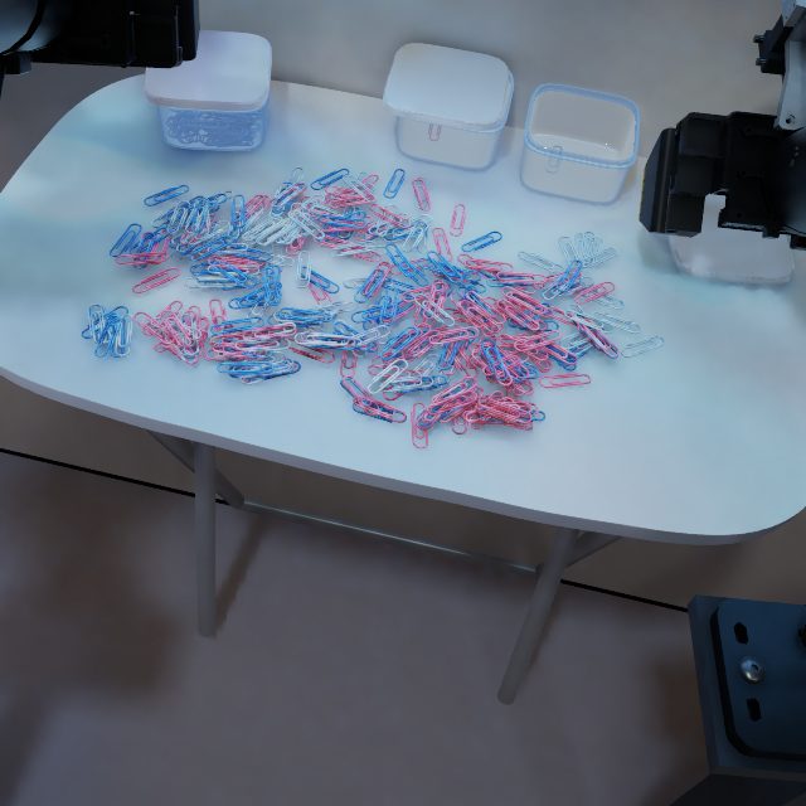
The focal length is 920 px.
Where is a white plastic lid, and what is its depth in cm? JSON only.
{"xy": [448, 101], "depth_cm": 60.7}
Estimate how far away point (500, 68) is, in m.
0.633
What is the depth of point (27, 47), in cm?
39.3
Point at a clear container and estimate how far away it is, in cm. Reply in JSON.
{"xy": [603, 151], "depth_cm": 66.0}
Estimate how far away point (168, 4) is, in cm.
43.7
